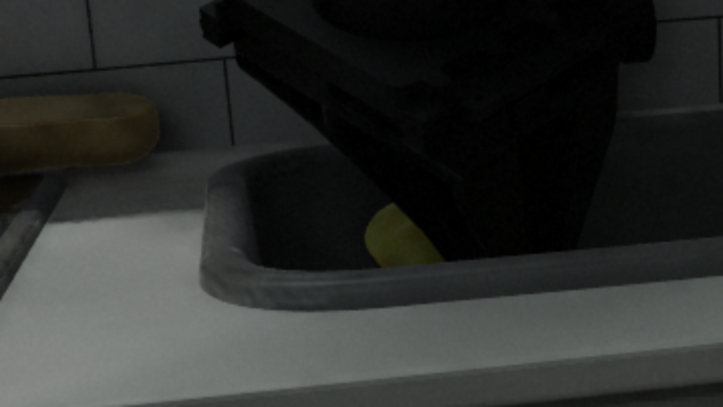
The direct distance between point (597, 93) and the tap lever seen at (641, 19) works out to 141 millimetres.
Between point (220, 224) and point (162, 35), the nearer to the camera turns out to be point (220, 224).
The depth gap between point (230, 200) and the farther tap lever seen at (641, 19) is 92 millimetres.
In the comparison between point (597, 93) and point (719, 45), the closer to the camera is point (597, 93).
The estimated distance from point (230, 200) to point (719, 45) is 239 millimetres.
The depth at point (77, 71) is 531 millimetres.
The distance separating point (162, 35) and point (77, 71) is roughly 35 millimetres.
